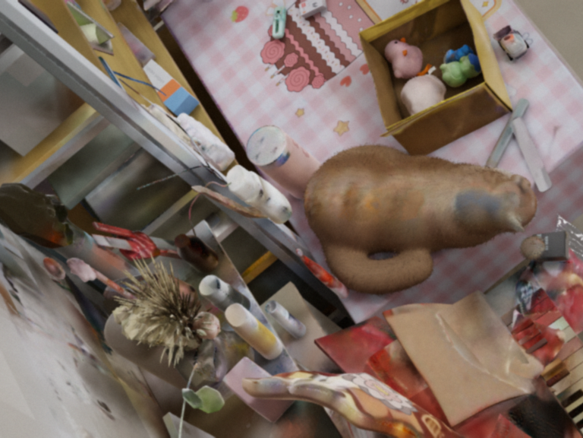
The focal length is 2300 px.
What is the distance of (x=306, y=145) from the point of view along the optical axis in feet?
14.357

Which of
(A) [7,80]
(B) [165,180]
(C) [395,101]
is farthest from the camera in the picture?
(C) [395,101]

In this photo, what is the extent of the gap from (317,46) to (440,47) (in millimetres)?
277

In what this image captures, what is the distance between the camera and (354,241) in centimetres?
414.8

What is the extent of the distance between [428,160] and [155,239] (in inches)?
20.63

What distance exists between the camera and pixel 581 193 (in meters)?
4.165

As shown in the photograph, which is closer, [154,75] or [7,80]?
[7,80]

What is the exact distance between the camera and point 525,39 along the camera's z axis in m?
4.224

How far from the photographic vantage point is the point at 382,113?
4.175 m

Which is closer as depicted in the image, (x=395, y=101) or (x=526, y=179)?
(x=526, y=179)

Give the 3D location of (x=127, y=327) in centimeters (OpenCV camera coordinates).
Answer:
(-25.2, 16.7, 354.4)

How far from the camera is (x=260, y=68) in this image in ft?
14.807

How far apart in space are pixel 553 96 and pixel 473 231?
1.050 ft

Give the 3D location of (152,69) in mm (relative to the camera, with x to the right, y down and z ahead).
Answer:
(-276, -295, 4543)

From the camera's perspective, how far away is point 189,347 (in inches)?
143.30

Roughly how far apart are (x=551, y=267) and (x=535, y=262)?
1.18 inches

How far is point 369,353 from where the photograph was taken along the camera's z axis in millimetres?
4032
